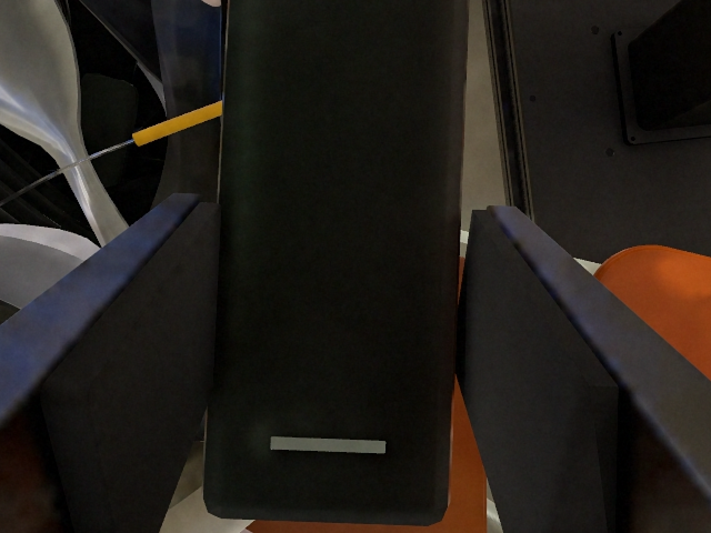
The depth of the yellow handled fork near (200, 113) is one hundred sixty millimetres.
The Euclidean distance from the point at (582, 84) to the point at (363, 26) measures eight hundred twenty-eight millimetres.
The distance from the camera to the point at (206, 247) comes out to sixty-three millimetres.
The image puts the point at (344, 243) at a depth of sixty-nine millimetres.
Of the pair the point at (363, 26) and the point at (152, 358), the one farther out is the point at (363, 26).
Between the point at (582, 84) and the point at (281, 500), the one that comes first in depth is the point at (281, 500).
The depth of the point at (388, 150) is seventy millimetres.
